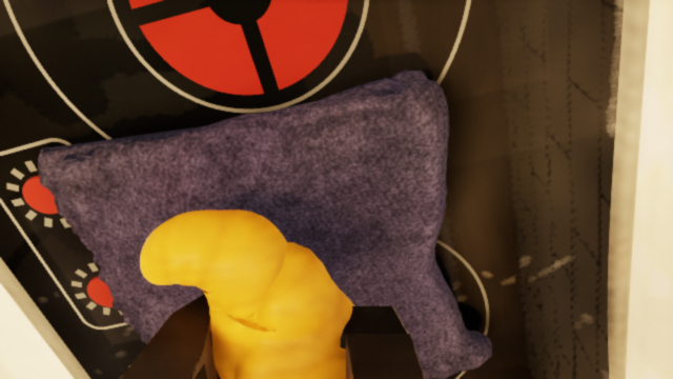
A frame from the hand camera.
depth of the point at (x=287, y=327) = 3.9 inches
depth at the yellow croissant at (x=280, y=315) = 3.9 inches
the point at (x=19, y=350) distance to camera = 7.0 inches
the point at (x=262, y=334) depth from viewpoint = 4.0 inches
the point at (x=220, y=58) z-depth = 4.8 inches
depth at the point at (x=300, y=153) = 4.6 inches
the point at (x=11, y=54) distance to camera = 4.8 inches
